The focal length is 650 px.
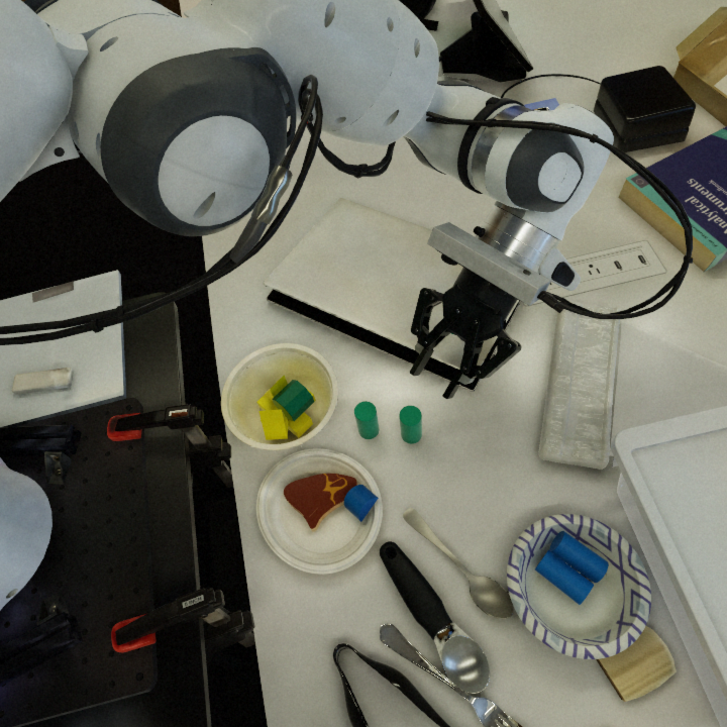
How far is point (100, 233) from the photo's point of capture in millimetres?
2119

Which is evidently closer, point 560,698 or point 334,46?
point 334,46

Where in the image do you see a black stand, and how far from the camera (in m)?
(478,52), 1.179 m

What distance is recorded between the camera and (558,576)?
0.744m

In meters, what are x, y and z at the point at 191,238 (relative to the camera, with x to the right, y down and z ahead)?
(-0.556, -0.403, 2.073)

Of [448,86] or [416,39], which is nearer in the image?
[416,39]

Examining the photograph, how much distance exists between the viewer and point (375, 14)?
0.421 meters

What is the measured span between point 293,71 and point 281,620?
611 millimetres

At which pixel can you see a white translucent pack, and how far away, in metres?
[563,437], 0.830 metres

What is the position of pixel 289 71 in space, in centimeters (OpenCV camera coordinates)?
(-4.7, -18.6, 40.3)

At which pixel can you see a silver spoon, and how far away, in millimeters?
(497, 597), 762 millimeters

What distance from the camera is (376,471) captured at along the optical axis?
85.4cm

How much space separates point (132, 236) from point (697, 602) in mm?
1924

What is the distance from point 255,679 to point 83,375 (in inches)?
33.49

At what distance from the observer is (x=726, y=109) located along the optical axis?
108.9 centimetres

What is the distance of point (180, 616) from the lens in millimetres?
599

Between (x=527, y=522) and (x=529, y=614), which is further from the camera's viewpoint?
(x=527, y=522)

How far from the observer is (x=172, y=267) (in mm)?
2021

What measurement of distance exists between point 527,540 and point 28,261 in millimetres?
1918

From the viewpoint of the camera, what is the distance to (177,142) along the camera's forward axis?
334 mm
